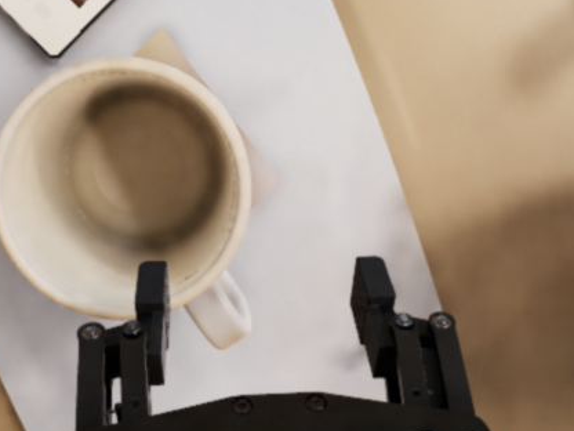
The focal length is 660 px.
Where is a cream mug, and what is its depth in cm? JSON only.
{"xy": [124, 169], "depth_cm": 28.0}
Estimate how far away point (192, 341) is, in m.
0.30
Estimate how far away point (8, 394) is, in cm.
29.7
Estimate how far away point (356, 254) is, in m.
0.29
